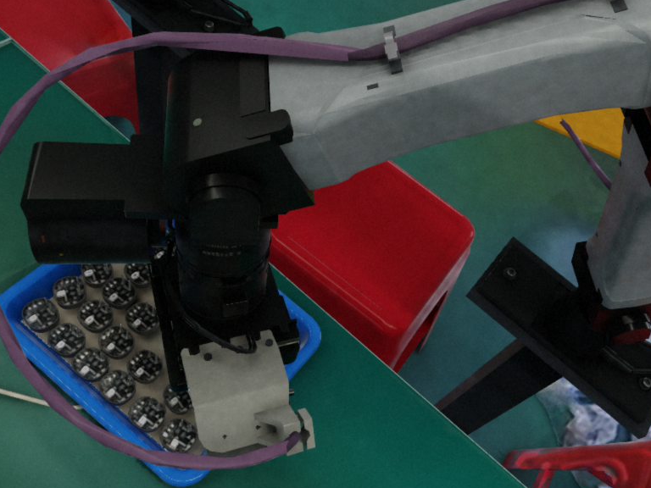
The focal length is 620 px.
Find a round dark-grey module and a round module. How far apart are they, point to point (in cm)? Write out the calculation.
Round dark-grey module: at (122, 296), depth ~ 53.1 cm
Round module: at (114, 387), depth ~ 49.2 cm
Difference in the image plane ~ 7.0 cm
Depth difference = 53.1 - 49.2 = 3.9 cm
Distance = sqrt(difference in the image plane**2 + depth difference**2) = sqrt(7.0**2 + 3.9**2) = 8.0 cm
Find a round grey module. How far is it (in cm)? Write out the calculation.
Position in the image: (147, 319)
Edges: (131, 306), (154, 330)
Span in pixels = sqrt((154 - 131)**2 + (330 - 306)**2) = 33 px
Physical span ~ 2.9 cm
Depth = focal length * physical span / span in pixels = 620 * 2.9 / 33 = 54.5 cm
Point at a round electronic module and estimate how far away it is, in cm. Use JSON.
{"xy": [83, 363], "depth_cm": 49.5}
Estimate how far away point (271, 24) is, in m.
1.817
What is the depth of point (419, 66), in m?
0.266
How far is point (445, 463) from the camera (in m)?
0.553
